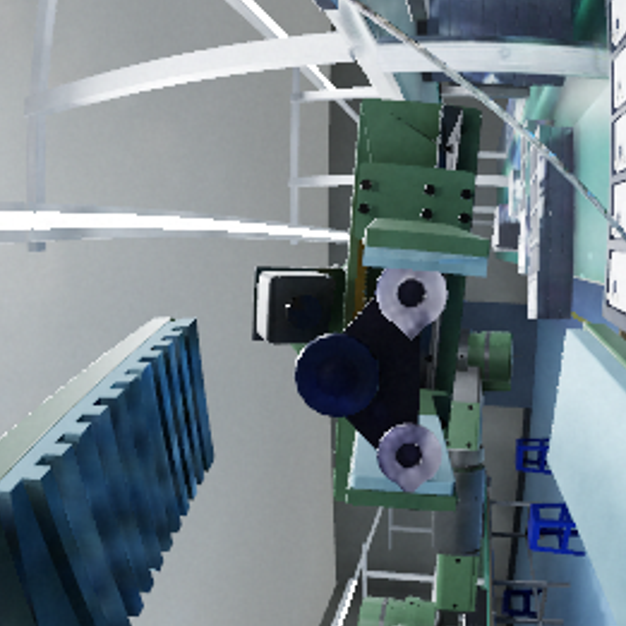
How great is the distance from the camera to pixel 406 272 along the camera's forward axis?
0.11 meters

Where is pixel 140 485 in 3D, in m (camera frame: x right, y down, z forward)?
(-0.020, 0.019, 0.061)

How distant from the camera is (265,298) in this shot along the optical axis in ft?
0.64

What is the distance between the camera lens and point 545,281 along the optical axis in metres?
1.28

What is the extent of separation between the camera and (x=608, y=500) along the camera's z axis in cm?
5.6

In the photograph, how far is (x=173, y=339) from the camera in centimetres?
7.6

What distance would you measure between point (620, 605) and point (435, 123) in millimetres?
175

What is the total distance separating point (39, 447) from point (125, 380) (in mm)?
16

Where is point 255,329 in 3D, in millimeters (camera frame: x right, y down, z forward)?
(-21, 6, 208)

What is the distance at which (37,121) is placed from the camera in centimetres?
99.7

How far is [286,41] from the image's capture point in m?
0.85

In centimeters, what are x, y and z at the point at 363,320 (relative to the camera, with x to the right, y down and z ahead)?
(1.0, 0.1, 11.4)

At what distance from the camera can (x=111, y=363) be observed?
2.64 inches

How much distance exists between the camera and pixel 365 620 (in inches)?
26.95
